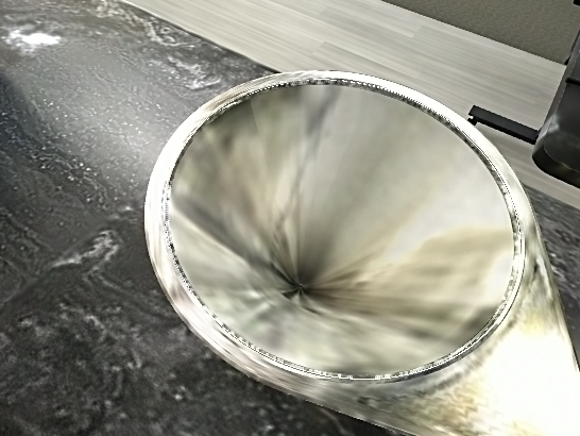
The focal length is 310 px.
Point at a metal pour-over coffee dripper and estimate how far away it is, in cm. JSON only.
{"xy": [250, 206], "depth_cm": 12.4}
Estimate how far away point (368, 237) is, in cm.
12.9
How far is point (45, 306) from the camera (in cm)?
16.0
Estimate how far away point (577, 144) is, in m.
0.35
